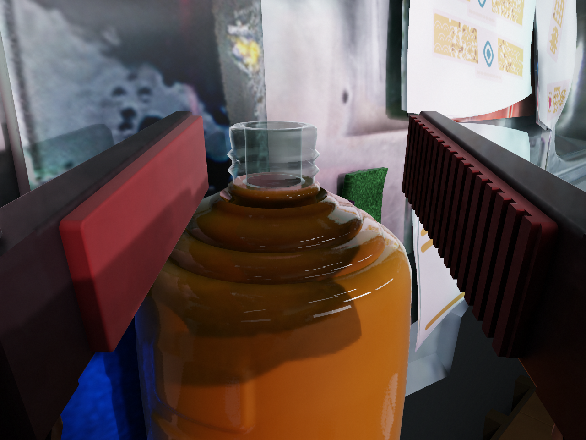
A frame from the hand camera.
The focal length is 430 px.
> For alignment with pixel <239, 91>, what lateral step should the arm take? Answer in centimetres.
left by 2.9 cm
> Robot, is pixel <368, 63> under 10 cm from your finger tips? Answer yes or no.
no
> the 3d offset from hand to pixel <265, 21> in hand frame
Answer in centimetres.
left by 2.0 cm, up by 3.4 cm, forward by 11.6 cm
> Please estimate how far pixel <239, 91> lies ahead of the gripper tips along its pointing axis. Answer in centimetres.
7.8 cm
